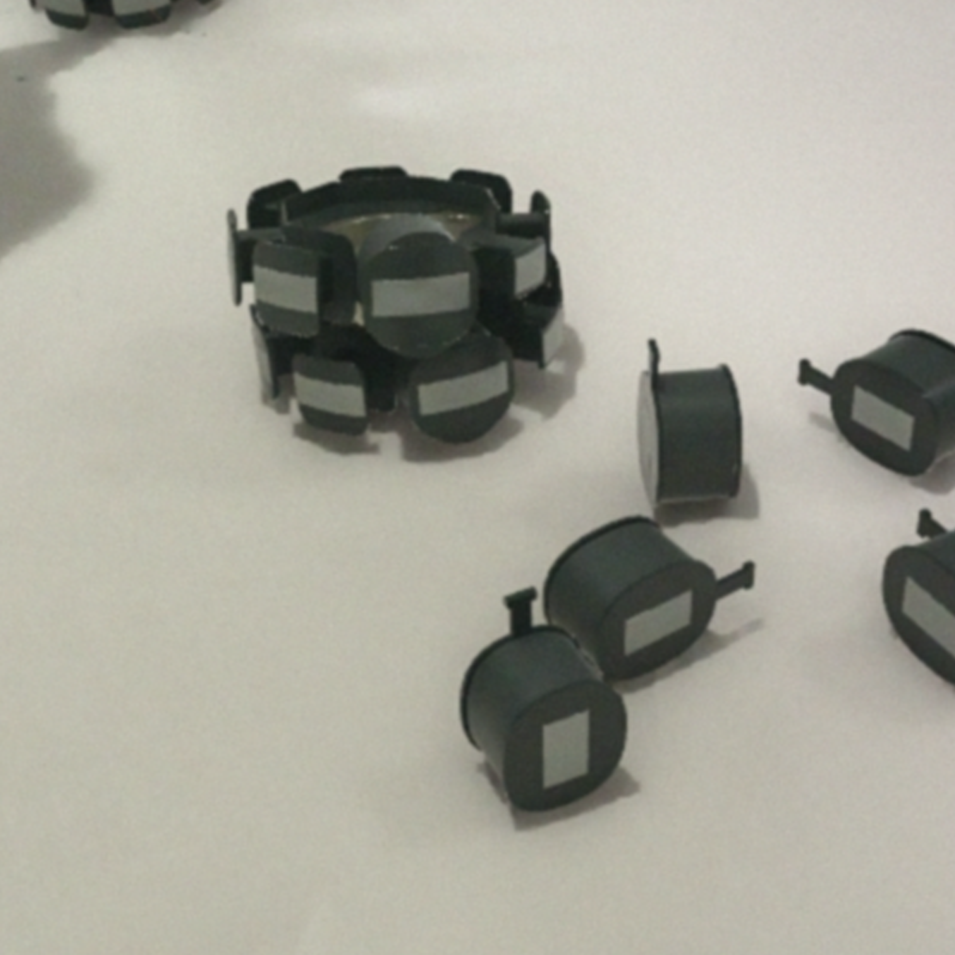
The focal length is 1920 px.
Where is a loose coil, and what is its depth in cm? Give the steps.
Location: (561, 740)
Endpoints: (485, 648), (597, 787)
Apparent span = sqrt((597 - 485)**2 + (787 - 648)**2) = 179 px
Physical span ~ 3.9 cm
Depth = focal length * physical span / apparent span = 1920 * 3.9 / 179 = 41.8 cm
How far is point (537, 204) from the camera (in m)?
0.510
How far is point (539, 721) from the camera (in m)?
0.383
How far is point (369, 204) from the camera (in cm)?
52.7
